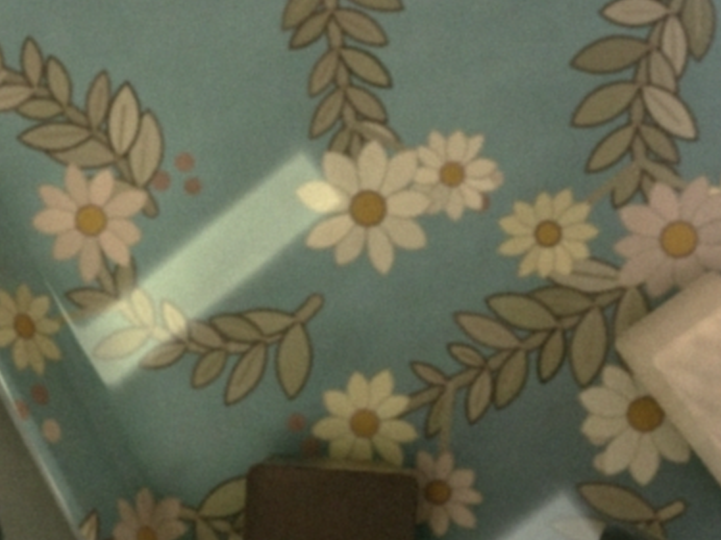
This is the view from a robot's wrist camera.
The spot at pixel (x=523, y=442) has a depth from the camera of 0.18 metres.
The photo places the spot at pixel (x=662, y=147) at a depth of 0.18 metres.
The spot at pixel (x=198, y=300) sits 0.18 metres from the camera.
